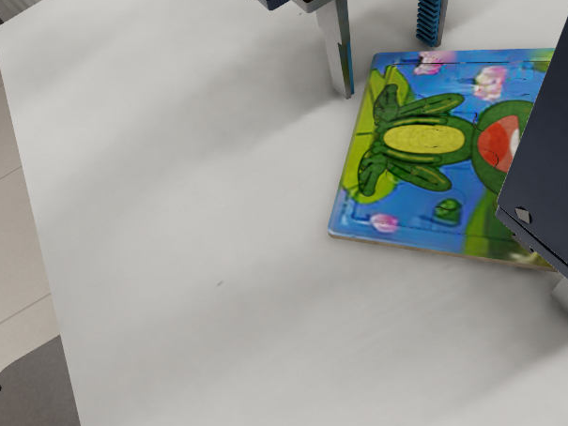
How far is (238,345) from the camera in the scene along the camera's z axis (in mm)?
231

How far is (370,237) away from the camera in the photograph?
24.6 centimetres

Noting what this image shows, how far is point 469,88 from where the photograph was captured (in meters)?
0.29

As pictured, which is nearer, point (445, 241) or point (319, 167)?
point (445, 241)

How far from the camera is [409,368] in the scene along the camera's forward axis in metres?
0.21

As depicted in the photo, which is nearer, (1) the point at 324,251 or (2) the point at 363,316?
(2) the point at 363,316

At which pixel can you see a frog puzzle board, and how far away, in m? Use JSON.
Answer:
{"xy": [473, 247], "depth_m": 0.233}

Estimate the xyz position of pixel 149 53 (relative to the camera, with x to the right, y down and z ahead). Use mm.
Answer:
(-125, -149, 392)

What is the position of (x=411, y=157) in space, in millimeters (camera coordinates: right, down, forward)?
(73, -32, 269)

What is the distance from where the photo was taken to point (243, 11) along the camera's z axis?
1.291 ft

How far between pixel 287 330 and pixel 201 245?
7.9cm

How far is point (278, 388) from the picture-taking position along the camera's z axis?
21.6cm

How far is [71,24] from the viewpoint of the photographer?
45.4 cm

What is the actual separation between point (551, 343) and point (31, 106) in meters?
0.43

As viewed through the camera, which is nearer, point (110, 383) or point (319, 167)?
point (110, 383)

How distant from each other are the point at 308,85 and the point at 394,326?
0.18 meters

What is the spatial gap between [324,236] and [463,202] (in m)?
0.07

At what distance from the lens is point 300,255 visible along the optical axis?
253mm
